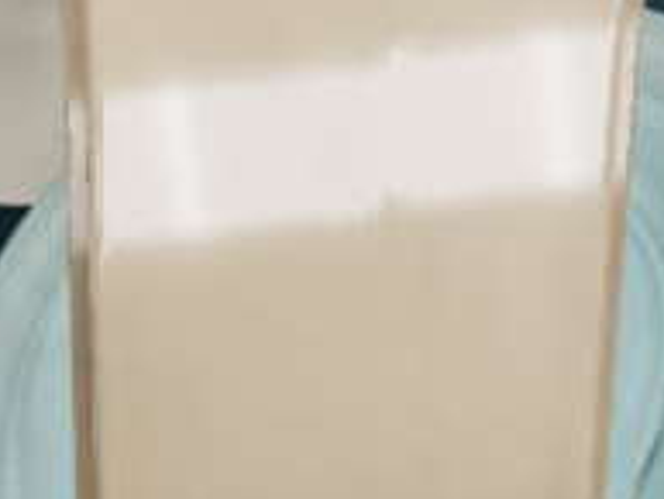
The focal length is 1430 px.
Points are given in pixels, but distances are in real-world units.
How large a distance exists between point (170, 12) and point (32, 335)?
23.1cm

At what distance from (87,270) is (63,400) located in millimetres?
275

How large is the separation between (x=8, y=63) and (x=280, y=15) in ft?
0.978

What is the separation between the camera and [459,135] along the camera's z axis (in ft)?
0.417

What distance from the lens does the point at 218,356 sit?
13.1 cm

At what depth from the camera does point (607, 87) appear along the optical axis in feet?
0.416

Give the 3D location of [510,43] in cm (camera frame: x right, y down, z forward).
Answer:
(1.5, -1.8, 12.5)

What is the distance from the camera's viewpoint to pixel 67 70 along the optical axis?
0.126 m

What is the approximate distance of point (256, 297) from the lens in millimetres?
130

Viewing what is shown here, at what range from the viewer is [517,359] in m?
0.134

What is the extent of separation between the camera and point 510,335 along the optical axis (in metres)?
0.133

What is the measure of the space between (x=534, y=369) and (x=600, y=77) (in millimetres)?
28

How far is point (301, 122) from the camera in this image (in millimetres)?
125

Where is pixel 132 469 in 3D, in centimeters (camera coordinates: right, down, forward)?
(-1.9, 2.1, 13.4)
